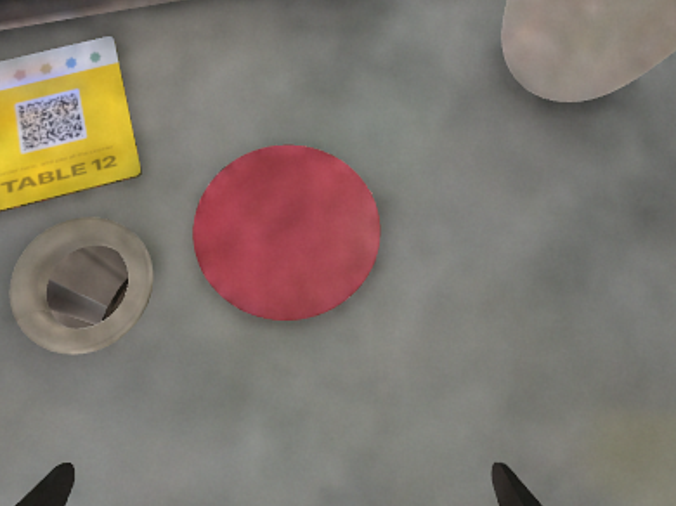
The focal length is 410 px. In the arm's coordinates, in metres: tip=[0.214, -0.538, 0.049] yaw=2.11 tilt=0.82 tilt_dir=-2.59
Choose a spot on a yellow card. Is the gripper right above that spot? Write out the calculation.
Yellow card: pixel (77, 120)
Going straight down, the gripper lands at: (297, 413)
Gap right in the image ≈ -0.119 m
Gap up in the image ≈ 0.150 m
Image right, in the arm's axes = (cos(yaw), sin(yaw)) = (cos(2.11), sin(2.11)) = (-0.513, 0.858)
Image up, in the arm's axes = (-sin(yaw), cos(yaw)) = (-0.858, -0.513)
Move = gap right × image right + gap up × image up = -0.119 × (-0.513, 0.858) + 0.150 × (-0.858, -0.513) = (-0.068, -0.179) m
New position = tip + move = (0.214, -0.538) + (-0.068, -0.179) = (0.146, -0.717) m
Distance to move = √((-0.068)² + (-0.179)²) = 0.191 m
Lined up (within 0.02 m)? 0.191 ≥ 0.02, so no
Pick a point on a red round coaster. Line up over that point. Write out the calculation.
Red round coaster: pixel (323, 220)
Going straight down, the gripper lands at: (297, 413)
Gap right in the image ≈ 0.012 m
Gap up in the image ≈ 0.092 m
Image right, in the arm's axes = (cos(yaw), sin(yaw)) = (cos(2.11), sin(2.11)) = (-0.513, 0.858)
Image up, in the arm's axes = (-sin(yaw), cos(yaw)) = (-0.858, -0.513)
Move = gap right × image right + gap up × image up = 0.012 × (-0.513, 0.858) + 0.092 × (-0.858, -0.513) = (-0.085, -0.037) m
New position = tip + move = (0.214, -0.538) + (-0.085, -0.037) = (0.129, -0.575) m
Distance to move = √((-0.085)² + (-0.037)²) = 0.093 m
Lined up already (within 0.02 m)? 0.093 ≥ 0.02, so no
